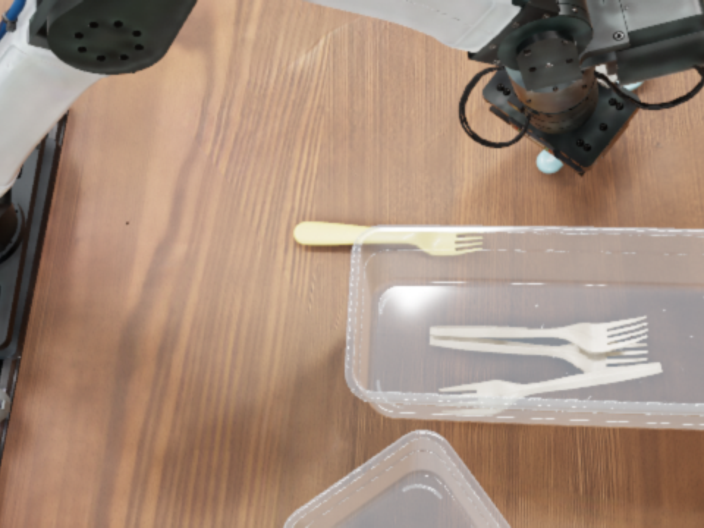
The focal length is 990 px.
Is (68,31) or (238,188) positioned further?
(238,188)

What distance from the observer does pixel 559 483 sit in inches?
29.85

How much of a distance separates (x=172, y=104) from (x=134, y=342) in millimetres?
225

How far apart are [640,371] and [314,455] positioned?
0.257 metres

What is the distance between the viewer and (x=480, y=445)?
0.773 metres

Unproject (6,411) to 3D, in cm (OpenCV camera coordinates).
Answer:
(-27.6, 11.8, 78.6)

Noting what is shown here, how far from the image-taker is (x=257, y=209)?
0.857 meters

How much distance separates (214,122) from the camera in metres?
0.890

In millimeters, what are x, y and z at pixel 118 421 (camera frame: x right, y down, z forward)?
(-190, 128, 800)

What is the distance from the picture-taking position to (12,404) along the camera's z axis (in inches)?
31.96

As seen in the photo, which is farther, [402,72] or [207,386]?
[402,72]

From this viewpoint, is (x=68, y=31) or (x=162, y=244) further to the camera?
(x=162, y=244)

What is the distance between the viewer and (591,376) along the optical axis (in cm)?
75.9

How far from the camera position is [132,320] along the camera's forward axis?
2.723 ft

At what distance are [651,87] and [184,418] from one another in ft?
1.605

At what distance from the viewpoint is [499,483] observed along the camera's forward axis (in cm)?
76.1

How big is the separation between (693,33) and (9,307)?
1.790 feet
